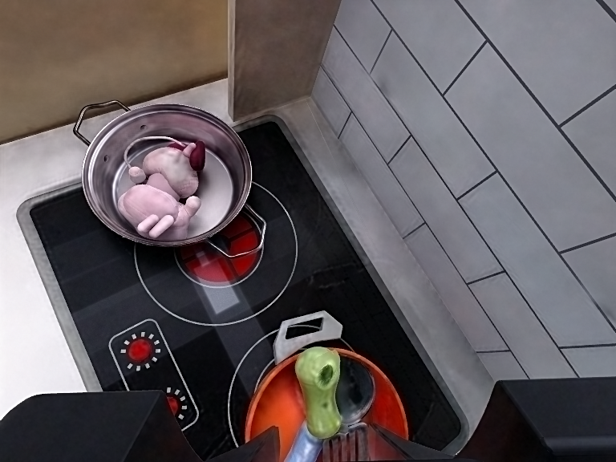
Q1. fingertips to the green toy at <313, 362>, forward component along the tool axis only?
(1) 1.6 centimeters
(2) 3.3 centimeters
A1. 2

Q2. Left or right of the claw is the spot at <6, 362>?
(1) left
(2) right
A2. 1

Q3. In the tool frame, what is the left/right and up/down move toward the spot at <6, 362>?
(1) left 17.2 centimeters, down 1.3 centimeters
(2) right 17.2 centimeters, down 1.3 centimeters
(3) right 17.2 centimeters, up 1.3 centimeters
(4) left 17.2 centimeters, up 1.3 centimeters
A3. 1

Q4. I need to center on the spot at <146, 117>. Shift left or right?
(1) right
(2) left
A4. 2

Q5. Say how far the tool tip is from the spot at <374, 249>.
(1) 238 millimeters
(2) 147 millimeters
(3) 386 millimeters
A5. 2

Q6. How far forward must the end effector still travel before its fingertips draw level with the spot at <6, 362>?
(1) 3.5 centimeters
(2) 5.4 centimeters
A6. 2

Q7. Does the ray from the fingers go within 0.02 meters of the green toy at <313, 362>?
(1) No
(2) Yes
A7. 2

